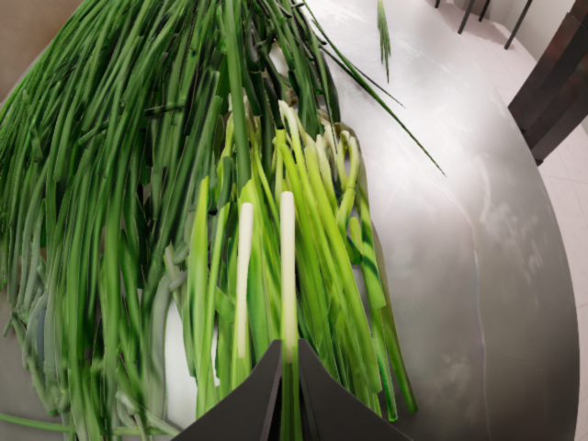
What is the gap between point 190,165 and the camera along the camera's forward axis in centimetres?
15.8

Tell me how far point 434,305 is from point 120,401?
0.193 meters

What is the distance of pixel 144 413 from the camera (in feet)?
0.357

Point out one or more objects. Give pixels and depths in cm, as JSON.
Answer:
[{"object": "green onion", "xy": [242, 353], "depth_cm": 10.8}]

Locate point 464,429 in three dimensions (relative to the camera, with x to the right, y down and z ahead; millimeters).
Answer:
(105, 129, 110)

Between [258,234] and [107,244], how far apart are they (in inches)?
3.56

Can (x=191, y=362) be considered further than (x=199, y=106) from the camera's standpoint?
No

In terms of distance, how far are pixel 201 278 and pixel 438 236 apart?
5.75 inches

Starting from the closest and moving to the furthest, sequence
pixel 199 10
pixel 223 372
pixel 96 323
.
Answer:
pixel 223 372 < pixel 96 323 < pixel 199 10

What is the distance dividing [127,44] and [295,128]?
0.136 metres

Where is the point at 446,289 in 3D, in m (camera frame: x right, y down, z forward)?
(0.094, 0.043, 0.148)

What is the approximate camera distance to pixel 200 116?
164 millimetres

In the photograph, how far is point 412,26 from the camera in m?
0.282

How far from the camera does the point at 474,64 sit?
0.252 m

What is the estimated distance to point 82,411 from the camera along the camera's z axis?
10.2 cm

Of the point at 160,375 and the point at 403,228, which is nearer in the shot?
the point at 160,375

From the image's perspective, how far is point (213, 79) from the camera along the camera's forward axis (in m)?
0.164

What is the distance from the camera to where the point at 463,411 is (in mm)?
116
